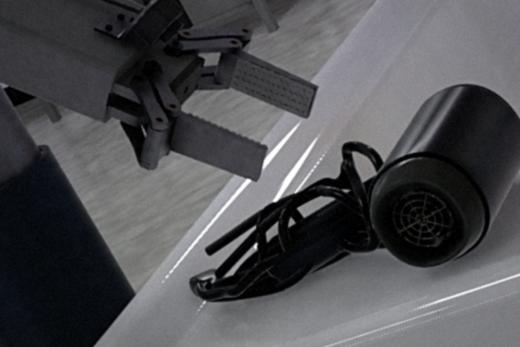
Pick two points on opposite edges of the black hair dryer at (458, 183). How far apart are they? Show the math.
Physical size ~ 7.4 cm
Edges: (399, 139), (497, 213)
Size in the image = sqrt((497 - 399)**2 + (213 - 139)**2) = 123 px
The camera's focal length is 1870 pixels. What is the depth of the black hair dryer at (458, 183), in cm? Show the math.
Distance from the camera = focal length * physical size / size in the image = 1870 * 7.4 / 123 = 112.5 cm
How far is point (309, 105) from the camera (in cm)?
120.0
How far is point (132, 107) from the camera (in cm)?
115.2
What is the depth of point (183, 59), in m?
1.183
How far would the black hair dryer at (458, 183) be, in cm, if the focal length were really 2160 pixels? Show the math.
Distance from the camera = focal length * physical size / size in the image = 2160 * 7.4 / 123 = 130.0 cm
